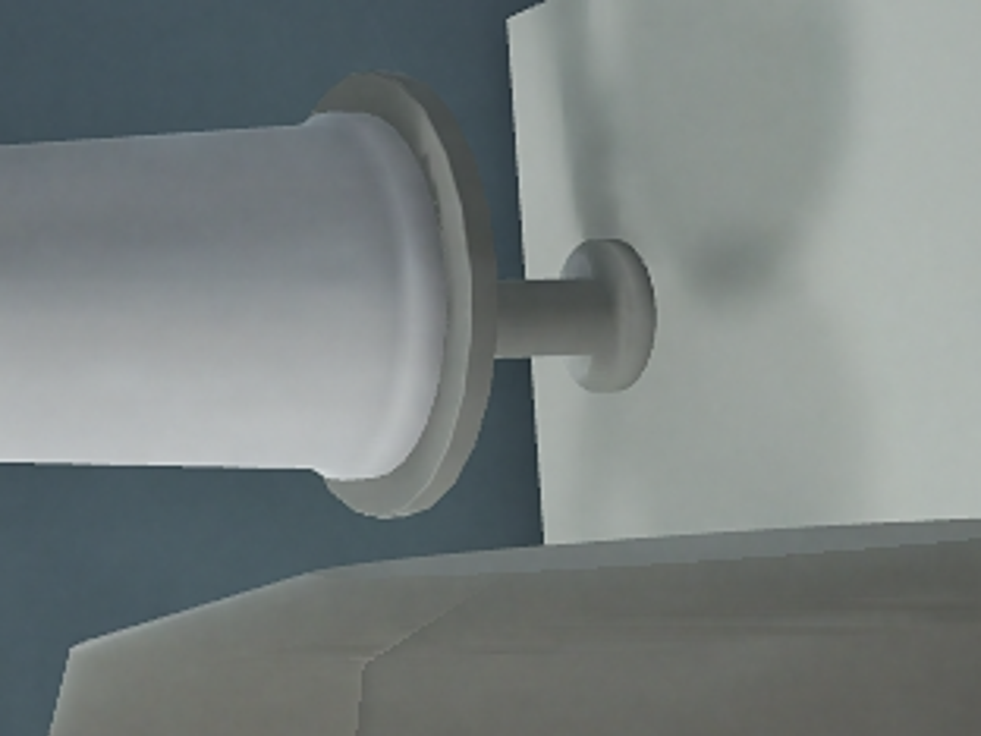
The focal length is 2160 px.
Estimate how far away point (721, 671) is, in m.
0.086
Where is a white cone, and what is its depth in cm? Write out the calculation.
Pixel: (136, 268)
Opposite edges: (17, 144), (17, 462)
Size in pixels = 462 - 144 = 318 px
True size: about 4.8 cm
Distance from the camera = focal length * true size / size in pixels = 2160 * 4.8 / 318 = 32.6 cm
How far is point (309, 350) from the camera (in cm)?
33.7
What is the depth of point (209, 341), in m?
0.330
